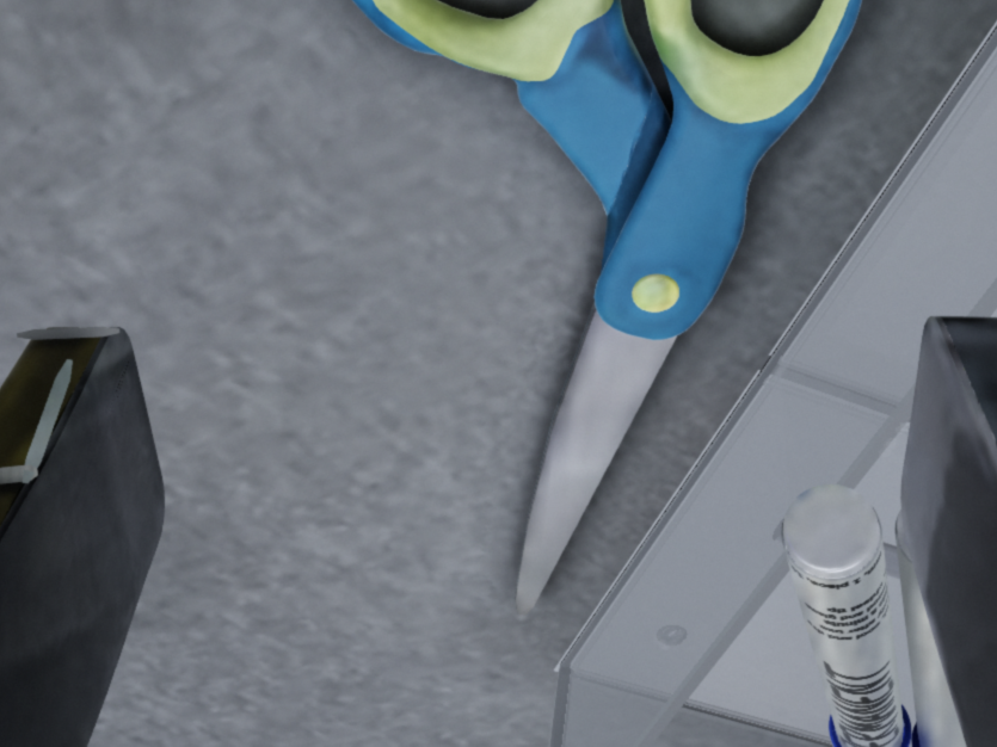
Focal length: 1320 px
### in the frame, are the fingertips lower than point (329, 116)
yes

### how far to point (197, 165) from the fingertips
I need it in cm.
13.8

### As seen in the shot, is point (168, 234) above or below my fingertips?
above

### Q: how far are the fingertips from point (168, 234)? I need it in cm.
14.6

